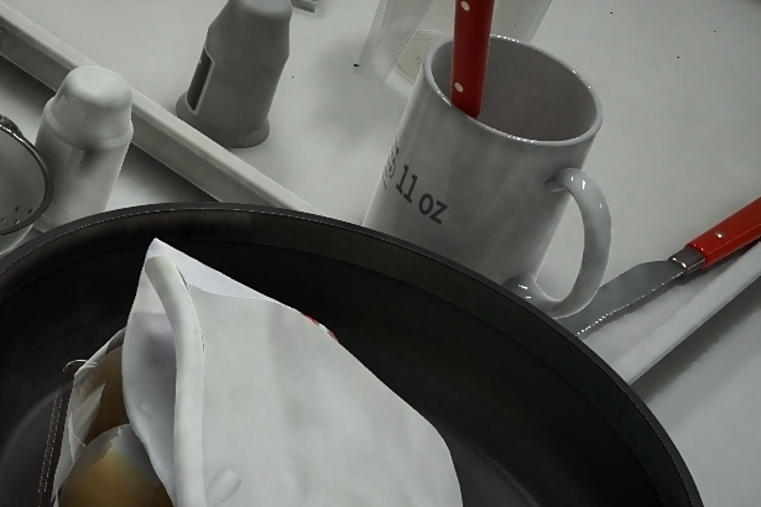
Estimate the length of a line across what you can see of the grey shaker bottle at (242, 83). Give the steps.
Actual size ≈ 3.8 cm
Opposite edges: (196, 67), (274, 95)
Apparent size = √((274 − 196)² + (95 − 67)²) = 83 px
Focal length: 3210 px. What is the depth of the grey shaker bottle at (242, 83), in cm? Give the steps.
Distance from the camera = focal length × actual size / apparent size = 3210 × 3.8 / 83 = 147.0 cm
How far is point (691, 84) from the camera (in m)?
1.647
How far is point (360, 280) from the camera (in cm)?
136.3
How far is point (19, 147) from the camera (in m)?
1.377
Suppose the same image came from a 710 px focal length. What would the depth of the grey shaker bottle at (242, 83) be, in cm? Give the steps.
Distance from the camera = focal length × actual size / apparent size = 710 × 3.8 / 83 = 32.5 cm
